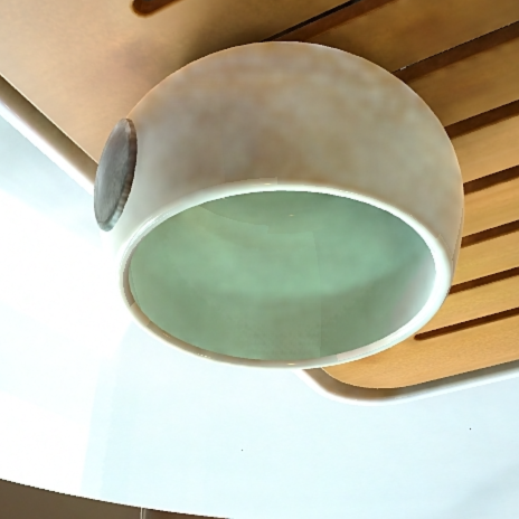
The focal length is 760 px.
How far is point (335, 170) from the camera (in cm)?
11.1
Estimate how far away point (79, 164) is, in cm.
16.5
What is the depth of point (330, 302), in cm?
16.1
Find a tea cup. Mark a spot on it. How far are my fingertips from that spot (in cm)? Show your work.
Where the fingertips would meet: at (273, 310), depth ≈ 11.2 cm
Tea cup: at (201, 205), depth ≈ 16.5 cm
Forward = object depth - fingertip depth = 16.5 - 11.2 = 5.3 cm
Right of the fingertips ≈ -1.5 cm
Down from the fingertips ≈ -1.2 cm
Total distance = √(forward² + right² + down²) = √(5.3² + (-1.5)² + (-1.2)²) = 5.6 cm
